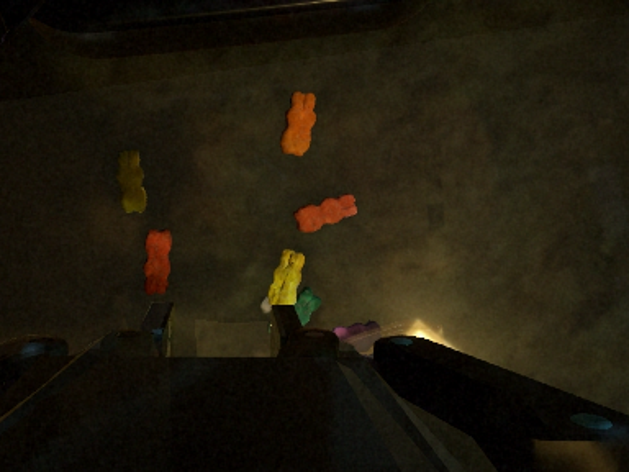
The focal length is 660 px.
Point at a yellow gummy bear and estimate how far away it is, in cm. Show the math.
Position in the image: (133, 176)
Opposite edges: (128, 151), (133, 211)
Apparent size = √((133 - 128)² + (211 - 151)²) = 60 px
Real size ≈ 2.8 cm
Distance = focal length · real size / apparent size = 660 · 2.8 / 60 = 30.8 cm
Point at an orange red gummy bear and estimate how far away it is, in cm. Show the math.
Position in the image: (154, 277)
Opposite edges: (154, 292), (158, 231)
Apparent size = √((158 - 154)² + (292 - 231)²) = 61 px
Real size ≈ 2.9 cm
Distance = focal length · real size / apparent size = 660 · 2.9 / 61 = 31.4 cm
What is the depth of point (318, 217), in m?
0.305
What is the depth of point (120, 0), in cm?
26.2
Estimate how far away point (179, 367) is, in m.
0.063
